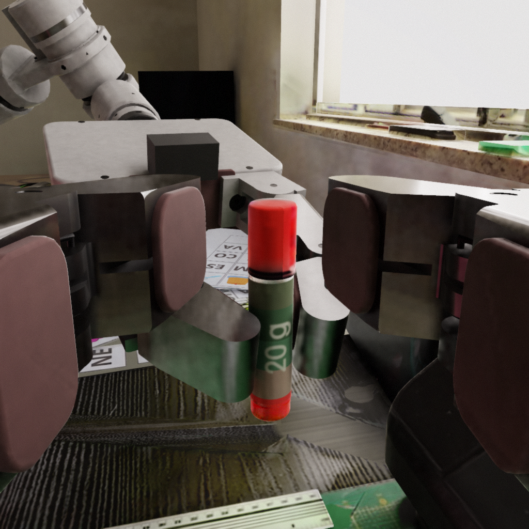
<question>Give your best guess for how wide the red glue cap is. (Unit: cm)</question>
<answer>1.9 cm</answer>
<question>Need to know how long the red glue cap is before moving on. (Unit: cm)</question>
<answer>3.3 cm</answer>
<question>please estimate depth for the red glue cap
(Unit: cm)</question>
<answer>18.7 cm</answer>
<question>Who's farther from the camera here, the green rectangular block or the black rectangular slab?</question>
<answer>the black rectangular slab</answer>
